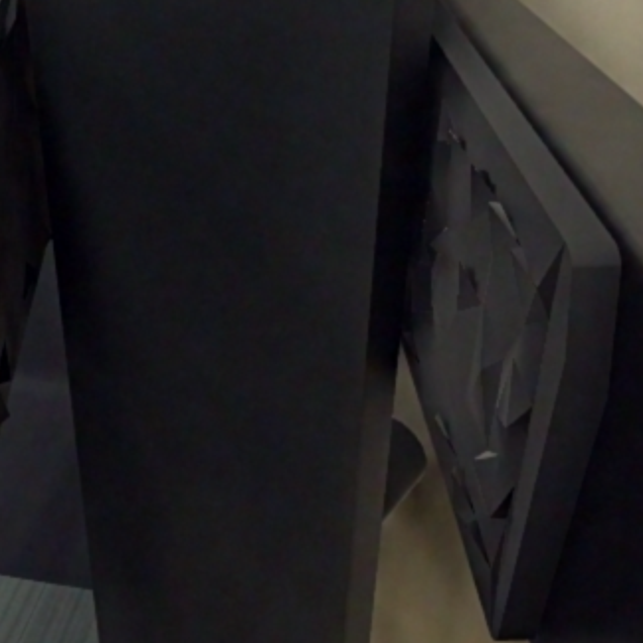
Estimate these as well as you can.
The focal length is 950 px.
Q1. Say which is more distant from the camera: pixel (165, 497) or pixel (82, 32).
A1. pixel (165, 497)

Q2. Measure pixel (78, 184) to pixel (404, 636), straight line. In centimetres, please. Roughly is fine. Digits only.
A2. 9

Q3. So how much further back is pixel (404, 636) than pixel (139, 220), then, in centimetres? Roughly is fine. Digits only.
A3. 7

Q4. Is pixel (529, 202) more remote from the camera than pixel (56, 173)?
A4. nope

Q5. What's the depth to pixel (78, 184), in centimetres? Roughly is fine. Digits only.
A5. 7

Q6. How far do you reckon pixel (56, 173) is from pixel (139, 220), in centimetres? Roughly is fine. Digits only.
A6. 1

